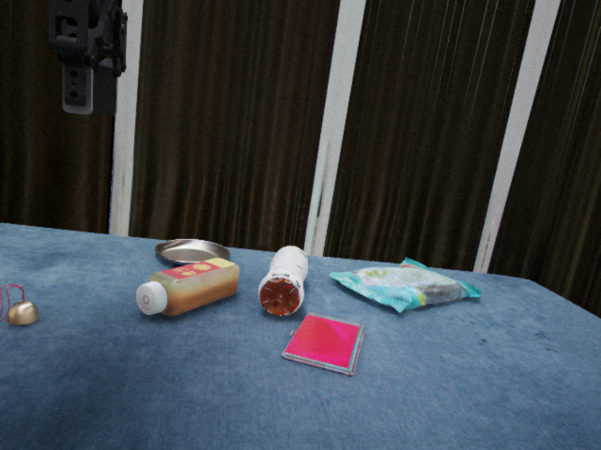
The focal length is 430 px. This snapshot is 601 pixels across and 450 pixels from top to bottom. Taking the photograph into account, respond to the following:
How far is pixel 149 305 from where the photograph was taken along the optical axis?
0.518 meters

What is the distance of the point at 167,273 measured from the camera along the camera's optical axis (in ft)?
1.809

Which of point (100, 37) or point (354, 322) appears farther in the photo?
point (354, 322)

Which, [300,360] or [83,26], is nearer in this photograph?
[83,26]

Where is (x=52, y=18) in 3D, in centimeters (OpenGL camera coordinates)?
(-18.4, 15.4, -31.7)

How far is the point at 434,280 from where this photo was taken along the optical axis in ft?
2.402

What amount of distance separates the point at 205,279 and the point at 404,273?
0.348 m

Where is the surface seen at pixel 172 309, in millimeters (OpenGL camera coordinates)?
(-159, -106, -531)

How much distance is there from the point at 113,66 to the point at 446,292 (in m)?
0.595

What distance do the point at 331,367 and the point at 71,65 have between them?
378mm

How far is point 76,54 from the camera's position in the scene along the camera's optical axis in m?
0.330

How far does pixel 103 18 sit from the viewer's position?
358 millimetres

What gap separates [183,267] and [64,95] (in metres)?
0.284

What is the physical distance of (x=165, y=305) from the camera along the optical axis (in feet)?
1.721

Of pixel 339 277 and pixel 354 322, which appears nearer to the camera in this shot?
pixel 354 322

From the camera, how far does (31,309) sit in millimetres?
473

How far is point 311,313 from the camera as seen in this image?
1.950 feet
